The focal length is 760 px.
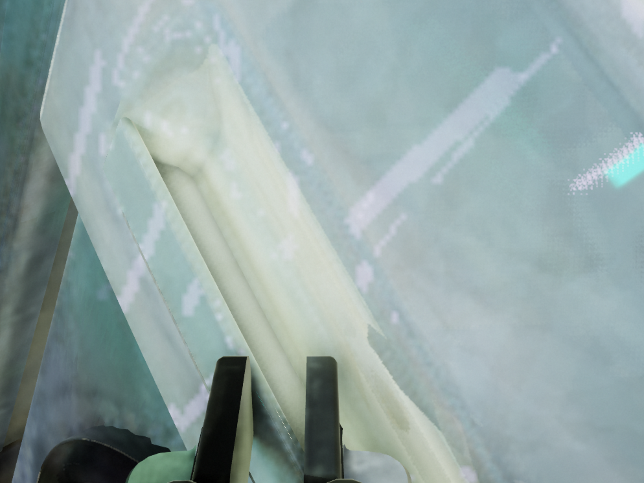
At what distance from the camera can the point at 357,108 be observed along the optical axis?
0.126 m

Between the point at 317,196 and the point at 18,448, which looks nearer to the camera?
the point at 317,196

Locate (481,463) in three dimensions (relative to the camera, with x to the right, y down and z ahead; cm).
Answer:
(2.6, 3.6, 12.2)

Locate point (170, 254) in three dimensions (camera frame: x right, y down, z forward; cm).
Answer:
(-3.6, 0.3, 18.0)

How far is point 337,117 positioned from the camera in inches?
5.10

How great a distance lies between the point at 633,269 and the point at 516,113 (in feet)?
0.086

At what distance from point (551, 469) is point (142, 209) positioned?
0.379 feet

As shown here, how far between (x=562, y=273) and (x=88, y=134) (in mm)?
141

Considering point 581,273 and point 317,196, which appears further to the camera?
point 317,196

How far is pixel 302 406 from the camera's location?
7.18 inches

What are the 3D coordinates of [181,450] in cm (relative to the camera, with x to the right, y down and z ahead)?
(-5.4, 8.0, 29.1)

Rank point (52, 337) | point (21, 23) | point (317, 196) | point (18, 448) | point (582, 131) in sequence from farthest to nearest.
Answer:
point (18, 448), point (52, 337), point (21, 23), point (317, 196), point (582, 131)

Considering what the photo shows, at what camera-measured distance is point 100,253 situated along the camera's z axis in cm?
21.6

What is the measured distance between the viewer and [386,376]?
14.5cm

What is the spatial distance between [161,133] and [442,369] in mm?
102

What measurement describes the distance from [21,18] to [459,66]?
30.6 cm

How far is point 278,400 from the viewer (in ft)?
0.598

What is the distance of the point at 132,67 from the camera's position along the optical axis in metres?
0.174

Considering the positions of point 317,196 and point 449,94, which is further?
point 317,196

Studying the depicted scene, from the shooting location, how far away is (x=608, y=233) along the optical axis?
0.325 feet

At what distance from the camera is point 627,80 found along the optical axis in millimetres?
94

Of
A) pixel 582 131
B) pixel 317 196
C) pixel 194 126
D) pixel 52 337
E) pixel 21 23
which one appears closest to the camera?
pixel 582 131

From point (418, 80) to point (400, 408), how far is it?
6.4 centimetres
